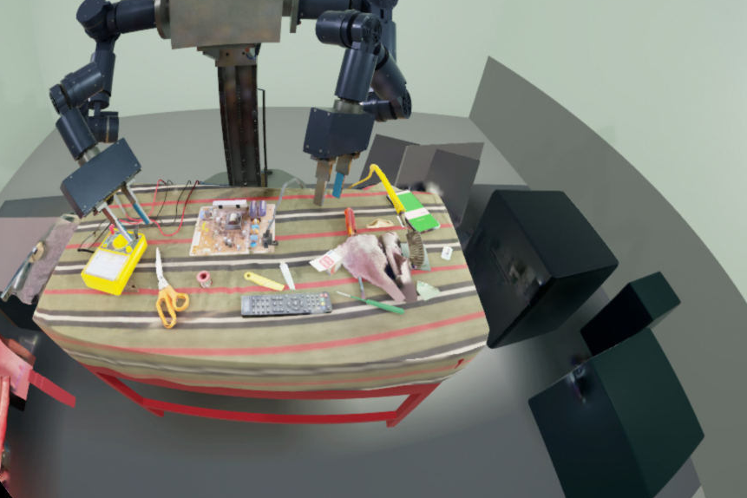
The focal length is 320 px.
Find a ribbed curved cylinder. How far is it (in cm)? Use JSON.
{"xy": [415, 258], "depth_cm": 67.4}
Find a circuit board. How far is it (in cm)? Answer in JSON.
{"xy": [237, 223], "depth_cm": 69.2}
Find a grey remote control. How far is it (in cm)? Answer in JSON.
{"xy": [269, 309], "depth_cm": 55.2}
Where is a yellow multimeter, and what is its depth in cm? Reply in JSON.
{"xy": [111, 254], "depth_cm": 50.7}
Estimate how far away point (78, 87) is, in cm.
36.0
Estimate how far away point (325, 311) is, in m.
0.579
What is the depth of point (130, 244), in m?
0.550
